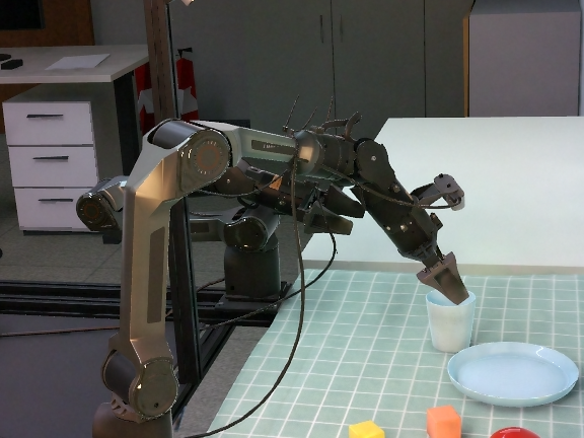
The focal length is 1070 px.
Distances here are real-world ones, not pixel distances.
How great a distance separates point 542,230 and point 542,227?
0.019 metres

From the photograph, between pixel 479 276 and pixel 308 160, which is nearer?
pixel 308 160

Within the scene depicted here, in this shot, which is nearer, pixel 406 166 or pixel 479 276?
pixel 479 276

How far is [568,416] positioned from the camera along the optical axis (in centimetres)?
144.9

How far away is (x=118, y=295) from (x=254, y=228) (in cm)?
34.0

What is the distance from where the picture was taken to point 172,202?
1231 millimetres

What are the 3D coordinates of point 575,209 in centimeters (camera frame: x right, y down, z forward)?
(59.7, -2.0, 228.7)

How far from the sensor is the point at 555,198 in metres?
2.368

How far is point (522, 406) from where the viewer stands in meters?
1.466

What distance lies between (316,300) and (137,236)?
0.694 m

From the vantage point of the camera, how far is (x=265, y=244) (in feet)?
5.935

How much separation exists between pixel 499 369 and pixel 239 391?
1.245 ft

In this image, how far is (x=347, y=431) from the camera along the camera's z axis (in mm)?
1438

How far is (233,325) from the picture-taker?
186.1 cm

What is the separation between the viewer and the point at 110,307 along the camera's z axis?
1902mm

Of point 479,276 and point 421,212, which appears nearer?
point 421,212

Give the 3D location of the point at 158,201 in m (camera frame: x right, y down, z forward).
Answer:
(-0.152, -0.020, 1.218)

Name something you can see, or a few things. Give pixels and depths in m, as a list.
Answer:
- blue plate [517,367]: 1.581 m
